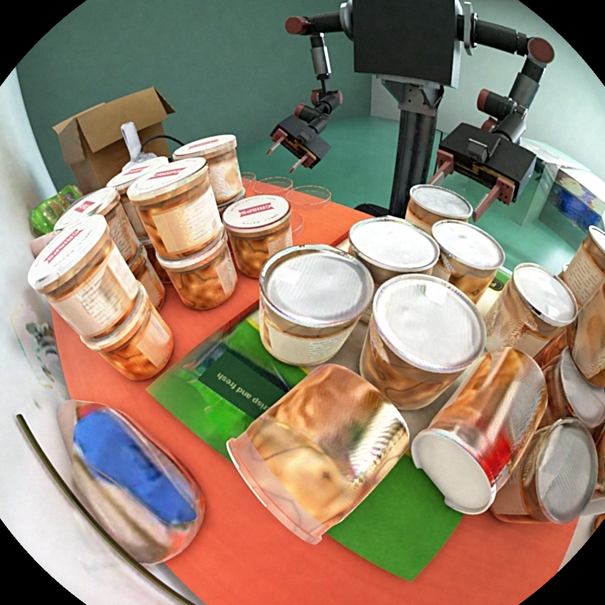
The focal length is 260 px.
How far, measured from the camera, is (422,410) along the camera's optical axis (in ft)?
0.619

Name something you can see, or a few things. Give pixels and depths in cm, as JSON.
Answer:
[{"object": "foil topped jar", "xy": [447, 340], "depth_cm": 14.3}]

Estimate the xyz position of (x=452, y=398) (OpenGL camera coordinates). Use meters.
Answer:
(0.104, -0.066, -0.148)

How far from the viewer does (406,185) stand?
94.3 cm

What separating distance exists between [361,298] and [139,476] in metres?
0.237

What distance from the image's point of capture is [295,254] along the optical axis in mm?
204

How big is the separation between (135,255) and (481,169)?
0.474m

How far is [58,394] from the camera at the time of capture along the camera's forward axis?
0.221 metres

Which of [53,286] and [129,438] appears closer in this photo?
[53,286]

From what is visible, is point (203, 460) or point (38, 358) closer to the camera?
point (203, 460)

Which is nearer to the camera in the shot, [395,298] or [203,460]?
[395,298]

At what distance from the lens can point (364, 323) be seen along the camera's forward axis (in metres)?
0.252

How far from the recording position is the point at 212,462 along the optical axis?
0.190 meters

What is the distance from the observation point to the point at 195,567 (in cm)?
11.9

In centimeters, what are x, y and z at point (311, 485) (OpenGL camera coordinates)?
(0.4, -8.6, -9.9)

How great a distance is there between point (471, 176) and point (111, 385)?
0.566m

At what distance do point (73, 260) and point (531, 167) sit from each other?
20.61 inches

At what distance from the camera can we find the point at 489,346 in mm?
212
